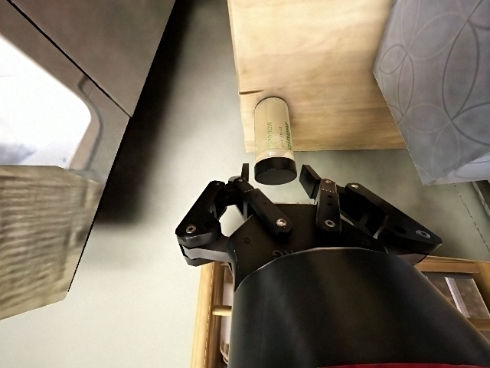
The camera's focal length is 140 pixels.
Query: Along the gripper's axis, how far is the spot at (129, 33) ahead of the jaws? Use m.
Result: It's 0.210 m.
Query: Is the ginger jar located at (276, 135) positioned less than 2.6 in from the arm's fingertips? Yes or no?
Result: yes
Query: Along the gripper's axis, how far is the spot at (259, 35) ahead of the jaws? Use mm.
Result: 25 mm in the pointing direction.
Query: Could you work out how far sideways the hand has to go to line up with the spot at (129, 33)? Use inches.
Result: Roughly 9.9 in to the left for the spot at (129, 33).
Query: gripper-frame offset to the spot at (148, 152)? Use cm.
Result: Using the gripper's own axes, the move from the fingertips to the spot at (148, 152) is 26.5 cm to the left, 3.7 cm down and 16.4 cm forward.
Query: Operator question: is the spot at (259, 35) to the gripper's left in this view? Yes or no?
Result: yes
